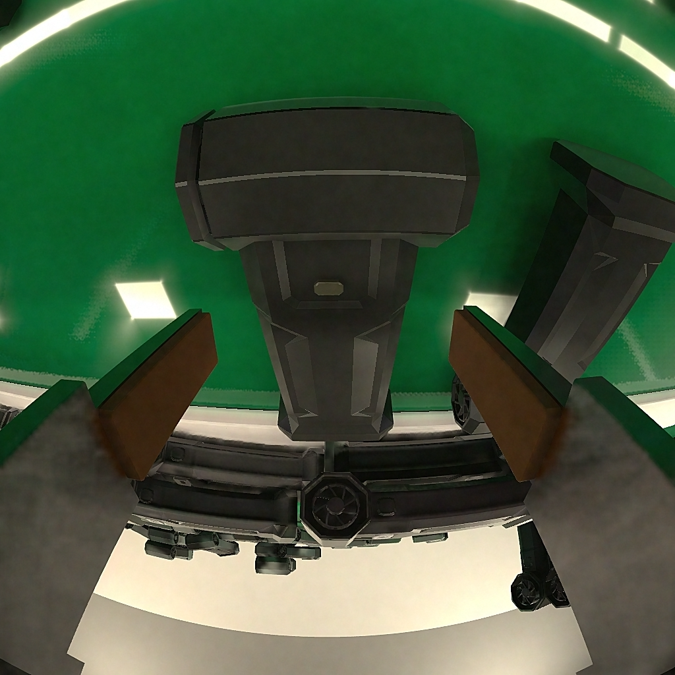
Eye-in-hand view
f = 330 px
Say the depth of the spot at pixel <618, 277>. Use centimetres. 8.5
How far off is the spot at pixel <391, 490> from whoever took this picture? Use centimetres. 17.4
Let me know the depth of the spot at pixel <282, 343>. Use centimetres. 11.3
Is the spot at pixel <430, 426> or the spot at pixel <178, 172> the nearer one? spot at pixel <178, 172>
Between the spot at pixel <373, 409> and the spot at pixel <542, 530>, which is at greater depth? spot at pixel <373, 409>
